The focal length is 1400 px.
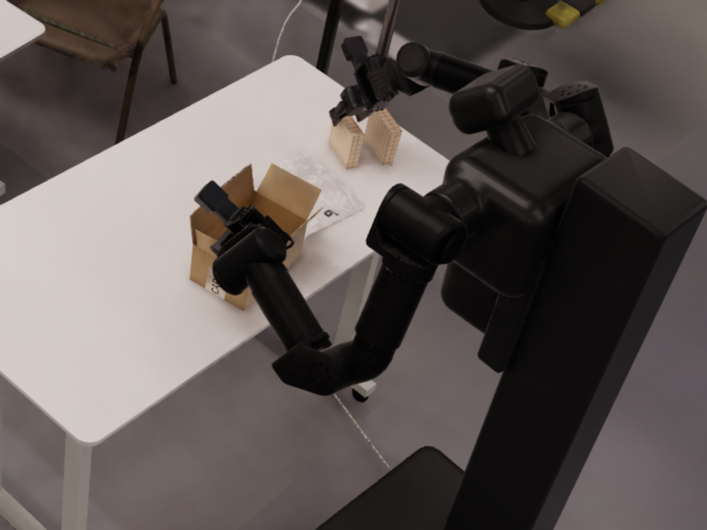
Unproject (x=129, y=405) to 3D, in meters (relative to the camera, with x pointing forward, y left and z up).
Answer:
(2.664, 0.426, -0.267)

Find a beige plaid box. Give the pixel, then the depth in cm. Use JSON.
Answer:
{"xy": [341, 142], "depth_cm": 324.0}

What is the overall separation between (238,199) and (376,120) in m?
0.474

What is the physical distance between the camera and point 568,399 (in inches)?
98.76

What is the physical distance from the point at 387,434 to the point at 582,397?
1324mm

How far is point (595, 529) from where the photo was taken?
365.7 cm

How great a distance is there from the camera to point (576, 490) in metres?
3.735

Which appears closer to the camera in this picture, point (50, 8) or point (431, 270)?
point (431, 270)

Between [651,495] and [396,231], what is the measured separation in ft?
5.754

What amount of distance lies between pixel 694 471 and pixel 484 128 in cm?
182.6

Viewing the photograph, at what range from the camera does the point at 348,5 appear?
16.706ft

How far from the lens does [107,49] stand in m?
3.992

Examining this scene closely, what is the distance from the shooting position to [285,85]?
344.4 centimetres

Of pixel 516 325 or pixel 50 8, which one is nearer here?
pixel 516 325

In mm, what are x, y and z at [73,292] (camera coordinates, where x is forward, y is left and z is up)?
(2842, 569, -55)

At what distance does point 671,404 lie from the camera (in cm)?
401.8

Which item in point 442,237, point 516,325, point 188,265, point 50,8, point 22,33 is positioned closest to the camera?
point 442,237

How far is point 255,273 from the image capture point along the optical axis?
2.494m
